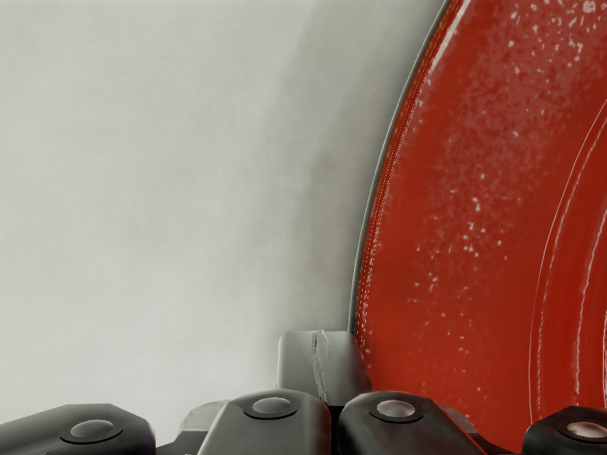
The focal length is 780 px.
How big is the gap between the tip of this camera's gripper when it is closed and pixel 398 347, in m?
0.01

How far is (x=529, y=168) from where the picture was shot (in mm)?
132

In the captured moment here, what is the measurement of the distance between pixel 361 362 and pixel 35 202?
7.7cm

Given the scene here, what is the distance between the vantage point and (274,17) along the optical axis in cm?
14.5

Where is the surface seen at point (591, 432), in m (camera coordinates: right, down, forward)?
(0.028, 0.020, 0.076)

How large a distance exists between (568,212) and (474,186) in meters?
0.02

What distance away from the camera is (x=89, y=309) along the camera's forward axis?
15.3 cm

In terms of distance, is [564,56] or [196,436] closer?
[196,436]

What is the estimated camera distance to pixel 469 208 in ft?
0.43

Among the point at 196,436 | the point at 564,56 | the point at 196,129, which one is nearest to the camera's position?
the point at 196,436

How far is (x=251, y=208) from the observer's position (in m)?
0.15

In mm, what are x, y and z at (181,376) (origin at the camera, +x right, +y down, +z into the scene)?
(-24, 30, 155)

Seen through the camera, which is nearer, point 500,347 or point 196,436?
point 196,436

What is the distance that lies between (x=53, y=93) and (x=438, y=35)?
7.3cm

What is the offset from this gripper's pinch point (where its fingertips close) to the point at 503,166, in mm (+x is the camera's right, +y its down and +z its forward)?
(31, -36, 1)

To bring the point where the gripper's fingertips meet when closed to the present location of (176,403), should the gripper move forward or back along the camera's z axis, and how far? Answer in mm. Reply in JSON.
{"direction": "forward", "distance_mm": 27}

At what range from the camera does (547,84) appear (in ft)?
0.42

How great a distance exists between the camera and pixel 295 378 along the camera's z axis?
0.10 m

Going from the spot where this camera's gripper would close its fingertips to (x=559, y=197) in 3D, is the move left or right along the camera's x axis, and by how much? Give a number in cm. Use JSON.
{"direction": "right", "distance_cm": 4.1}

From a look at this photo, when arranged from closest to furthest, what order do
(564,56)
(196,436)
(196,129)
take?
(196,436), (564,56), (196,129)

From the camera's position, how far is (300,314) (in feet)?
0.50

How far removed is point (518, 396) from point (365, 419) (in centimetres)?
6.8

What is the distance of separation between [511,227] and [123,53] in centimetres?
7.8

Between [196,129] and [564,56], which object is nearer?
[564,56]

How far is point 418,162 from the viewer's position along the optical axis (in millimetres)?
125

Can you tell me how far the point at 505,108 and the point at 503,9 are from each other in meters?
0.02

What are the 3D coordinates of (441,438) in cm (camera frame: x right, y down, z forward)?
(1.3, 2.0, 7.5)
